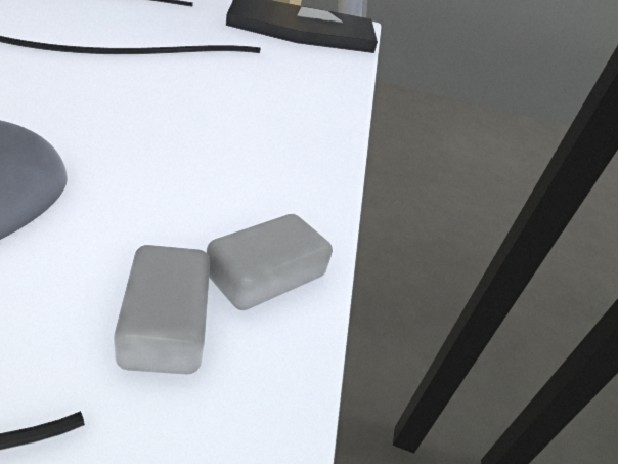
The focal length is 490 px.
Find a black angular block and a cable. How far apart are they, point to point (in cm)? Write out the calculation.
Black angular block: at (277, 12), depth ≈ 42.3 cm
Cable: at (89, 49), depth ≈ 31.5 cm
Offset in the image plane ≈ 14.8 cm
Depth offset = 42.3 - 31.5 = 10.8 cm
Total distance = sqrt(offset in the image plane^2 + depth offset^2) = sqrt(14.8^2 + 10.8^2) = 18.3 cm
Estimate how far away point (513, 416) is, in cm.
98.4
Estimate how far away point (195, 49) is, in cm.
34.4
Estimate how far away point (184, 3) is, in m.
0.438
